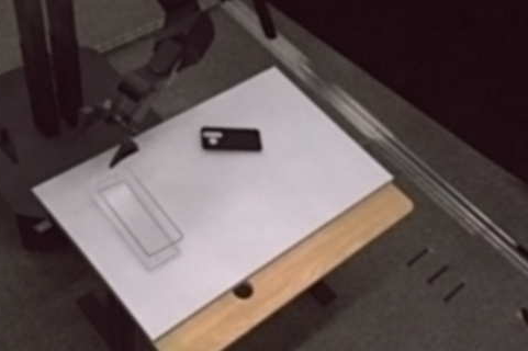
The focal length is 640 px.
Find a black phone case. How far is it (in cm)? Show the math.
Pixel: (245, 144)
Opposite edges: (201, 138), (261, 140)
Size in pixels = √((261 - 201)² + (140 - 138)²) = 60 px
Actual size ≈ 16.4 cm
Depth = focal length · actual size / size in pixels = 640 · 16.4 / 60 = 174.9 cm
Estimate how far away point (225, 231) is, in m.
1.56
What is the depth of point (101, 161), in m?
1.63
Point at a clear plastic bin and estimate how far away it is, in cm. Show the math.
Pixel: (156, 249)
Opposite edges: (103, 172), (170, 259)
Size in pixels = √((170 - 103)² + (259 - 172)²) = 110 px
Actual size ≈ 26.8 cm
Depth = focal length · actual size / size in pixels = 640 · 26.8 / 110 = 155.9 cm
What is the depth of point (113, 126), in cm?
139.6
